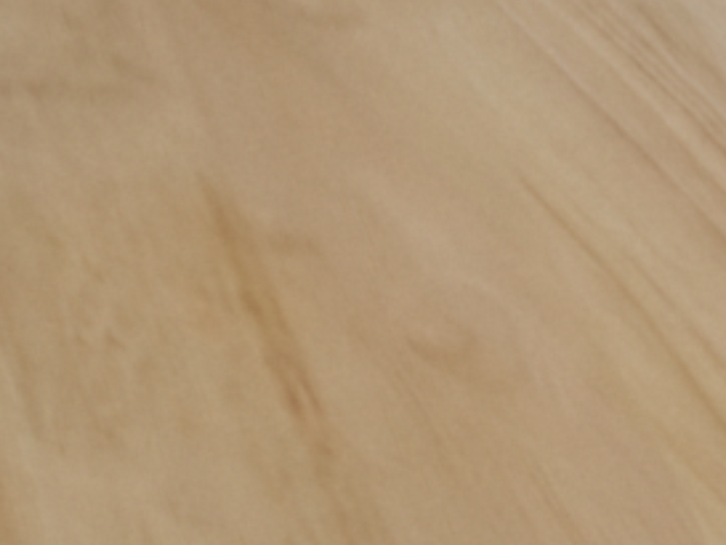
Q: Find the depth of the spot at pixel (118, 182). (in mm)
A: The camera sees the spot at pixel (118, 182) at a depth of 739 mm.
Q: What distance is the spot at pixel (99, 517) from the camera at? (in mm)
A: Along the camera's viewing axis, the spot at pixel (99, 517) is 653 mm out.
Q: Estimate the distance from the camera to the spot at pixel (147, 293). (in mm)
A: From the look of it, the spot at pixel (147, 293) is 711 mm from the camera.
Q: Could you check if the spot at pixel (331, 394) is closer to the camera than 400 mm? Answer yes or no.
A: No.
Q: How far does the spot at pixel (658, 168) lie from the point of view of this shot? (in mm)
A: The depth of the spot at pixel (658, 168) is 783 mm.
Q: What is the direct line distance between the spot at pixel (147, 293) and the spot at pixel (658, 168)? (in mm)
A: Going straight from the spot at pixel (147, 293) to the spot at pixel (658, 168) covers 124 mm.
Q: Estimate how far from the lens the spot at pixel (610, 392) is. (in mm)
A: The range from the camera to the spot at pixel (610, 392) is 714 mm.
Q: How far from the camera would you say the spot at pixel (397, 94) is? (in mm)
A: The distance from the camera to the spot at pixel (397, 94) is 787 mm.
